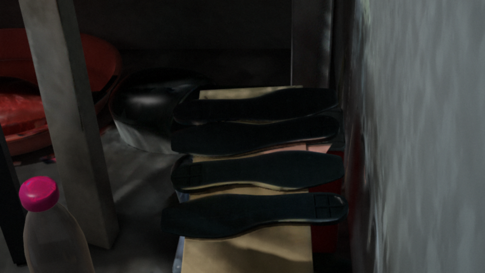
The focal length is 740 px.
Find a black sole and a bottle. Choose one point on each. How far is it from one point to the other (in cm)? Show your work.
Black sole: pixel (196, 218), depth ≈ 96.0 cm
Bottle: pixel (50, 232), depth ≈ 96.8 cm
Offset across the image ≈ 19.3 cm
Depth offset = 96.8 − 96.0 = 0.8 cm
Straight-line distance = √(offset across the image² + depth offset²) = √(19.3² + 0.8²) = 19.3 cm
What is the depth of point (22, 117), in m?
1.435
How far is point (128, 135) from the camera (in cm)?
147.5
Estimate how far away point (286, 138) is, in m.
1.059
